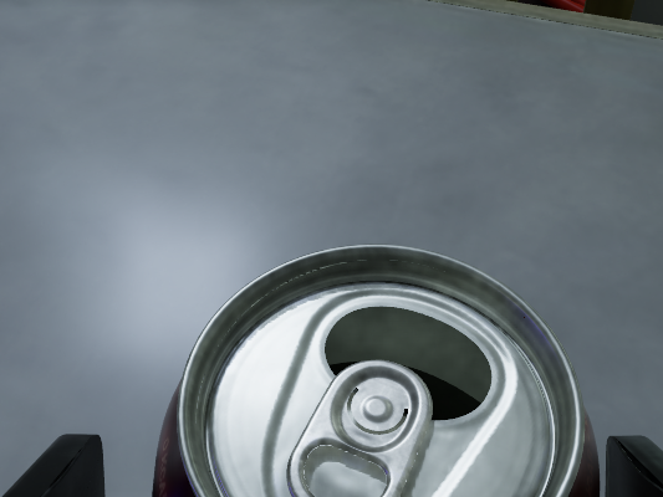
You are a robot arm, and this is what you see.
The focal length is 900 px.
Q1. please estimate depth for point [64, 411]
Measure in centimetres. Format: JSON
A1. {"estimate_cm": 25.9}

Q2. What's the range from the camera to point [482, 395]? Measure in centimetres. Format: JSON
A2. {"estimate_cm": 16.3}

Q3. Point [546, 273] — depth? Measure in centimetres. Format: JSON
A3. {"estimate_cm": 28.8}

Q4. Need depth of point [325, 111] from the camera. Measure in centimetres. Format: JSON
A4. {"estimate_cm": 34.0}

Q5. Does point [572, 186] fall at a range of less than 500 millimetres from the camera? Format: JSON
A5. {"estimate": true}

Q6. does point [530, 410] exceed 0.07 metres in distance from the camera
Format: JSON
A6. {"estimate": true}

